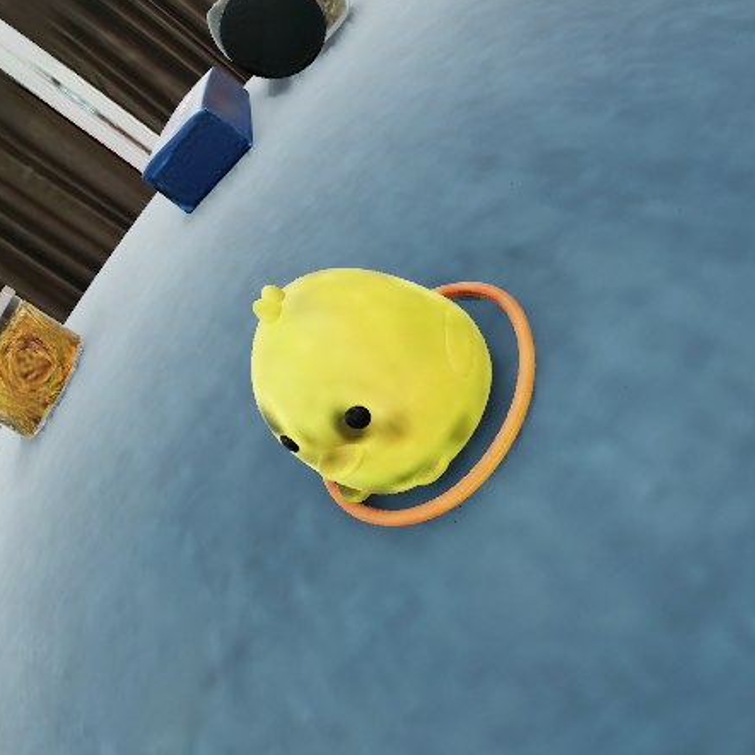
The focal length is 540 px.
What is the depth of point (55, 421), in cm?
29.5
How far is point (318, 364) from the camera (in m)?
0.071
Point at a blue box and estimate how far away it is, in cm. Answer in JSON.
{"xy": [198, 135], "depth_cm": 27.2}
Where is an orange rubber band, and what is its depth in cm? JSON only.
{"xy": [496, 455], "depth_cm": 7.1}
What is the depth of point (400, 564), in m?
0.075
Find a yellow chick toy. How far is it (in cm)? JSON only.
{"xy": [378, 357], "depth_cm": 7.1}
